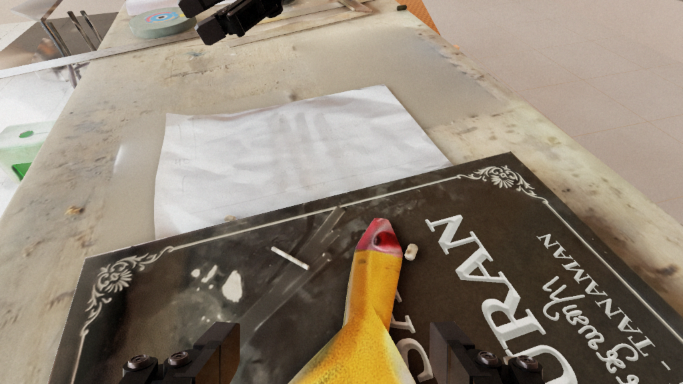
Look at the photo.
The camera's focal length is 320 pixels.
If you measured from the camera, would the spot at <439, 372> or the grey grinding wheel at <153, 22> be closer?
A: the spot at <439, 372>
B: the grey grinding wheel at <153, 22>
A

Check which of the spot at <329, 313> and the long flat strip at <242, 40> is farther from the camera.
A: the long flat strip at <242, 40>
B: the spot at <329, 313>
A

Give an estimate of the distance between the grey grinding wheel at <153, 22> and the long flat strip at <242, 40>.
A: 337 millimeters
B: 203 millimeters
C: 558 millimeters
B

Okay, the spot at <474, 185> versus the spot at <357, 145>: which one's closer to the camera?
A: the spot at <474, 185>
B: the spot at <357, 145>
A

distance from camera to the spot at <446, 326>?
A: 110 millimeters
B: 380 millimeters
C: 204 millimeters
A

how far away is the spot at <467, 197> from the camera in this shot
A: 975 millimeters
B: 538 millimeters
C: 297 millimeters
C

